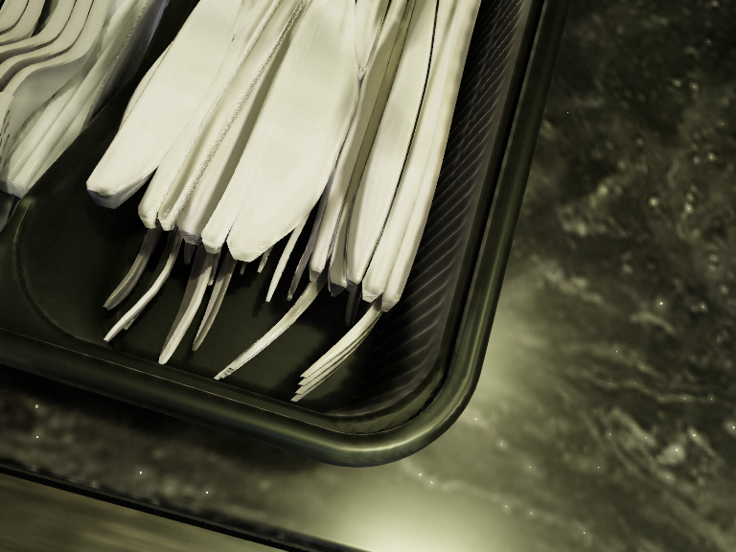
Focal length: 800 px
(1) From where this photo was taken, how far away is the white fork at <76, 104>? [cm] Round it. Write numbers in words.
Solution: Twenty-one centimetres
(2) I'm trying to tell which is farther from the camera, the white knives at <194, 293> or point <662, 205>.
Solution: Point <662, 205>
(3) Measured from the camera, is point <66, 388> farther than point <120, 387>?
Solution: Yep
(4) Is point <94, 414> in excess of 9.6 centimetres from the lens?
Solution: Yep
(5) how far is it the white knives at <194, 293> to the white fork at <76, 104>
[cm] Round it. Write numbers in words.
Solution: Six centimetres
(6) For point <139, 403> and point <609, 313>, whose distance to the camera is larger?
Solution: Point <609, 313>
